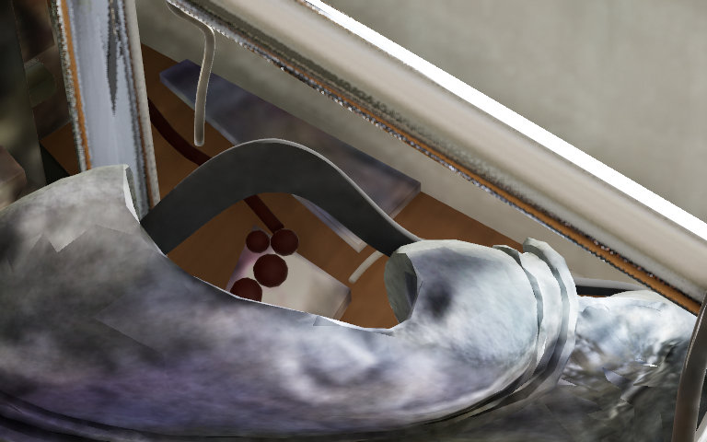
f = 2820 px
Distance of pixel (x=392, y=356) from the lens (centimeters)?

about 84.9 centimetres

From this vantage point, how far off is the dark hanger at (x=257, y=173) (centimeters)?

about 86.9 centimetres

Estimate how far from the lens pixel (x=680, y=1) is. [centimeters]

about 229.8 centimetres

